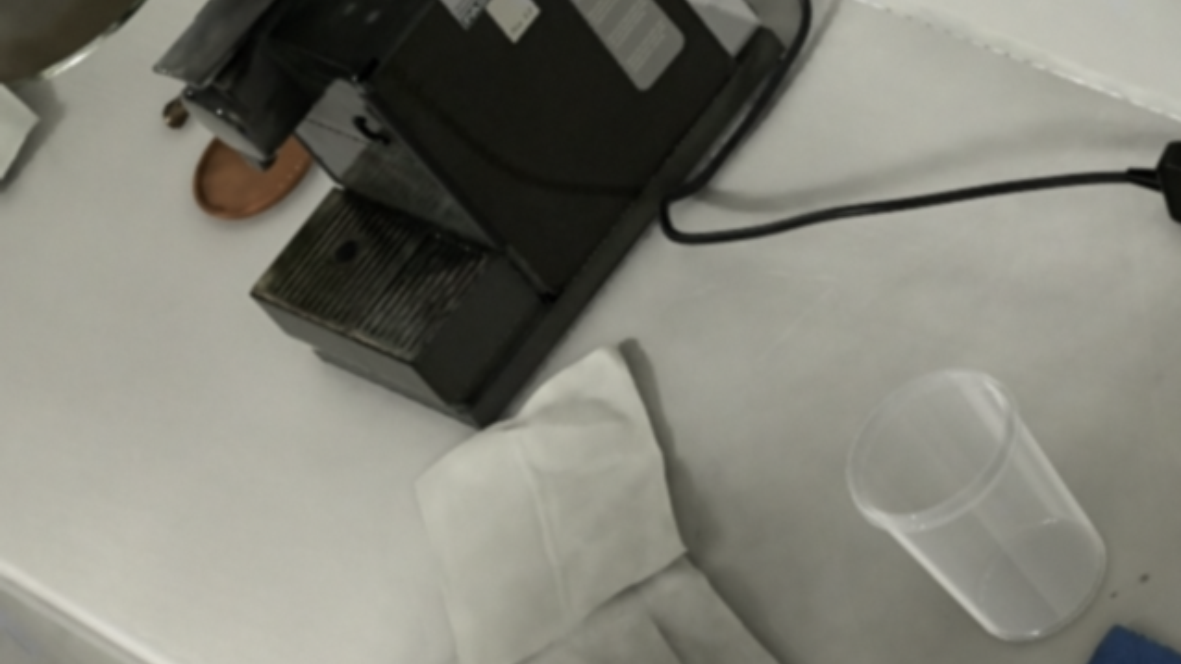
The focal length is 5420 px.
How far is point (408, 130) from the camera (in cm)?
314.2
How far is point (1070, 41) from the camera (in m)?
2.163
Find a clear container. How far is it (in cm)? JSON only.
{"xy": [1015, 541], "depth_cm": 284.6}
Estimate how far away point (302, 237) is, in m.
3.320
